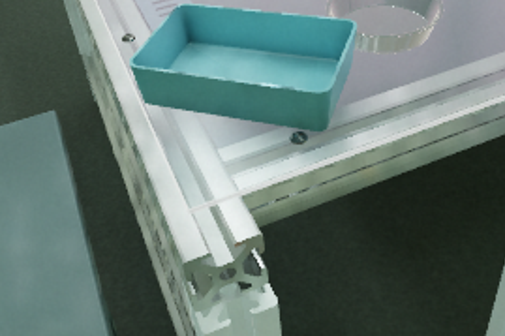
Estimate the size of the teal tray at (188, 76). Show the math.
Physical size ≈ 12.4 cm
Edges: (139, 47), (346, 77)
Apparent size = √((346 - 139)² + (77 - 47)²) = 209 px
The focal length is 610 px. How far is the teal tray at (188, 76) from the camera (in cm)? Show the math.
Depth = focal length × physical size / apparent size = 610 × 12.4 / 209 = 36.2 cm
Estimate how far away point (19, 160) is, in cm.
51.2
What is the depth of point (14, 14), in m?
2.124
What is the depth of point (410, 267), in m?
1.158
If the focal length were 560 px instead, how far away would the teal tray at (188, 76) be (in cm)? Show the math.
Depth = focal length × physical size / apparent size = 560 × 12.4 / 209 = 33.2 cm
